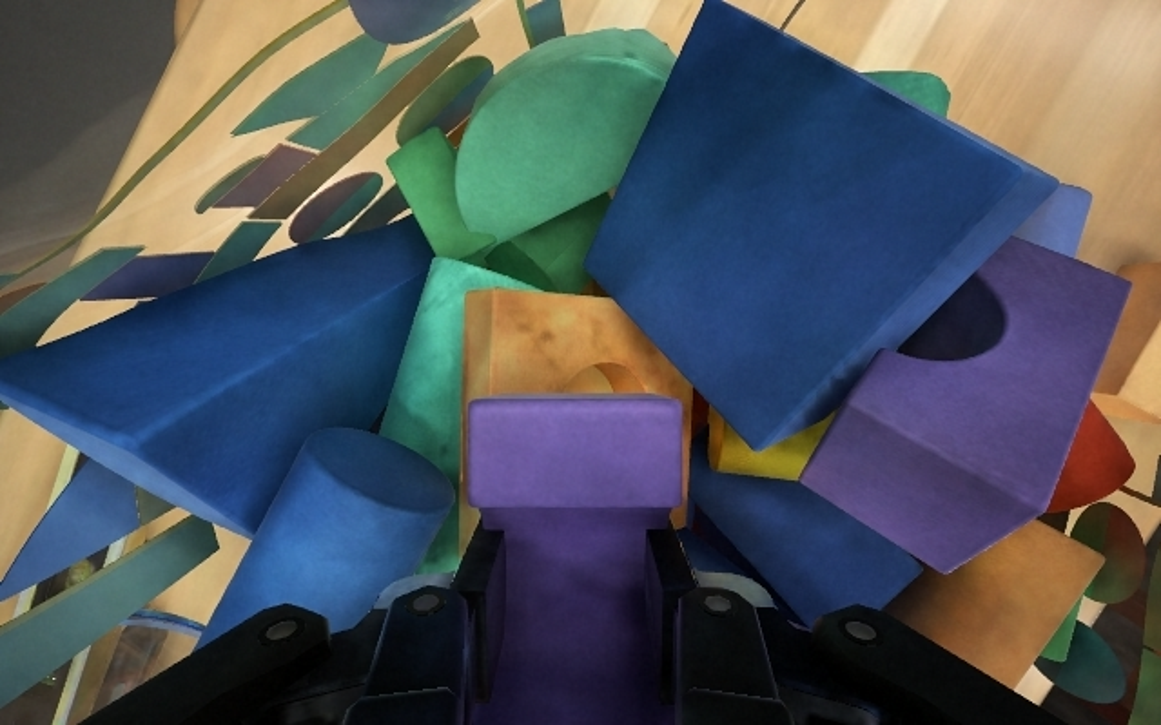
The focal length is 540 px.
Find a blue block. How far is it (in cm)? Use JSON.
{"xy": [719, 227], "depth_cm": 12.6}
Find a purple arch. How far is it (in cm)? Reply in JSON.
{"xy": [991, 359], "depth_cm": 11.7}
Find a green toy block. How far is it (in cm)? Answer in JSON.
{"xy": [581, 145], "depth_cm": 14.2}
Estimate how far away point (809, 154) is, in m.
0.108
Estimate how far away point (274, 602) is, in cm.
11.8
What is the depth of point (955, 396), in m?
0.112
